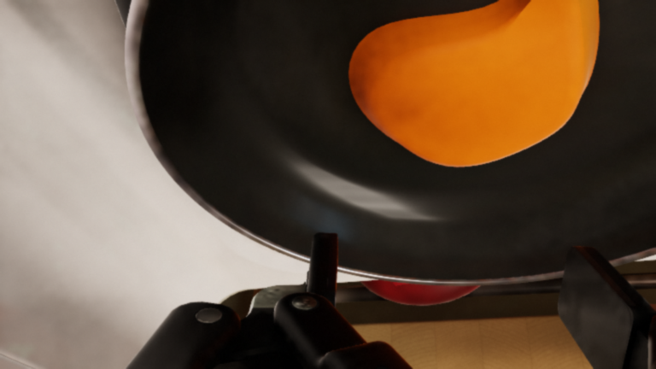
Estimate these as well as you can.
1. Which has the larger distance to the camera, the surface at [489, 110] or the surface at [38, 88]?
The surface at [38, 88]
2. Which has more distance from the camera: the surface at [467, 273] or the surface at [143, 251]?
The surface at [143, 251]
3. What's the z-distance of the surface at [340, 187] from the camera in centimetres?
24.7 cm
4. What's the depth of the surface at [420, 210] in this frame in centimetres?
25.5 cm
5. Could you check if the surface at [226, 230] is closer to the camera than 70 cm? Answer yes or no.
Yes
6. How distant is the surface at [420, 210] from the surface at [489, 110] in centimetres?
7.8 cm
